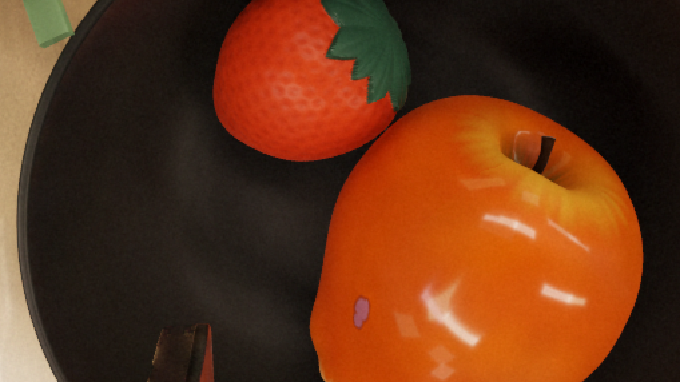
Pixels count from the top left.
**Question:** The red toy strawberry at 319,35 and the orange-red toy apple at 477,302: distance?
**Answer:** 70 mm

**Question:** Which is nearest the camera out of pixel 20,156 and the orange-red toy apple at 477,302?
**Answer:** the orange-red toy apple at 477,302

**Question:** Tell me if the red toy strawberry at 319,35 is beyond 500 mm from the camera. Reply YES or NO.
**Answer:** NO

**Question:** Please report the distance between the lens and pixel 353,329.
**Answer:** 228 mm

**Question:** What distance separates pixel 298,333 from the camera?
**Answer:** 285 mm

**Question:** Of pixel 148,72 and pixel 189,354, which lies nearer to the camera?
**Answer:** pixel 189,354

